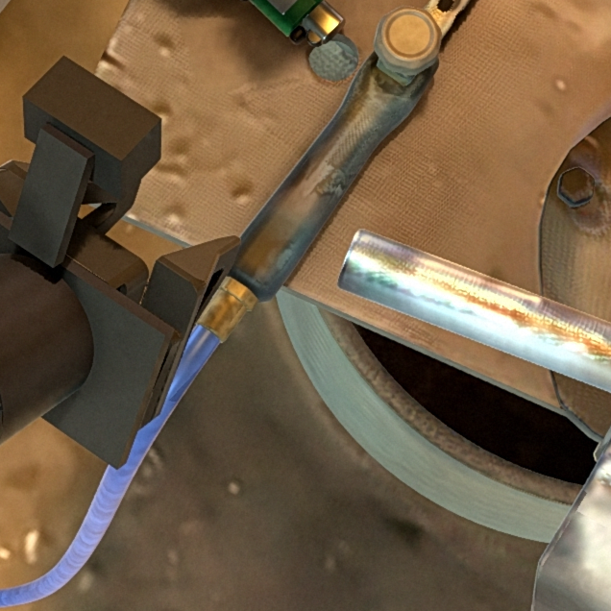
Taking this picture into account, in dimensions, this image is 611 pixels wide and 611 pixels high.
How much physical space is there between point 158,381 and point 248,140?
0.640 ft

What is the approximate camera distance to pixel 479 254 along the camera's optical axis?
3.770 ft

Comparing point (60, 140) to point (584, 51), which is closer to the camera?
point (60, 140)

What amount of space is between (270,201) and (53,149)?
215mm

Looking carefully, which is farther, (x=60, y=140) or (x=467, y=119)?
(x=467, y=119)

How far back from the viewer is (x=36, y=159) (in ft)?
3.037

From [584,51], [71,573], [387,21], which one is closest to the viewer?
[387,21]

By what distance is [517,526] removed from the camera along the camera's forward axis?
2.039 m

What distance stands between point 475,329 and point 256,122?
0.229m

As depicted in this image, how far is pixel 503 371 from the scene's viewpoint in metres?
1.139

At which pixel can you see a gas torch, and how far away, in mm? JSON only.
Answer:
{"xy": [283, 248], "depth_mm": 1115}

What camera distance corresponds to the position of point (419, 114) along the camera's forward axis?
3.811ft

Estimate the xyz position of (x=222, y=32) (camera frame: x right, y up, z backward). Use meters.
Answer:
(-0.035, 0.116, -1.165)

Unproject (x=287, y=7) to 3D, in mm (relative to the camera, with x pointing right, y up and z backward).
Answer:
(-7, 125, -1152)

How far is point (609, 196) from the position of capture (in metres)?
1.147

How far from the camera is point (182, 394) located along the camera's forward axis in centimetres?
111.9

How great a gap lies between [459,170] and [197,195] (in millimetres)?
111

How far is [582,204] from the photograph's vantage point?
1.146 metres
